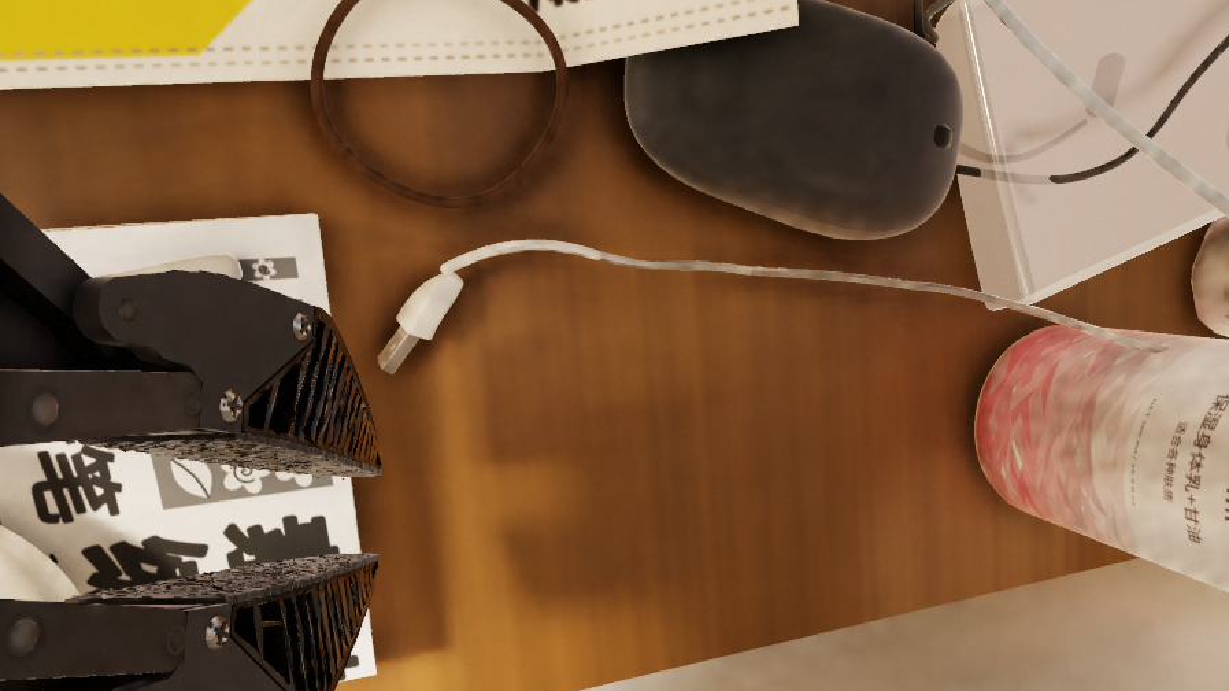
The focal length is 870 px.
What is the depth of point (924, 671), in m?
0.275
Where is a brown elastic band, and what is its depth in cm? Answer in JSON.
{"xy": [347, 155], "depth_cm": 22.5}
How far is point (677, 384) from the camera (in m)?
0.267
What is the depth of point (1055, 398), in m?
0.262
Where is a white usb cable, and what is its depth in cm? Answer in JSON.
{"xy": [430, 292], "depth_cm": 22.8}
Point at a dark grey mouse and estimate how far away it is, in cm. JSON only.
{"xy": [872, 108], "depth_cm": 23.7}
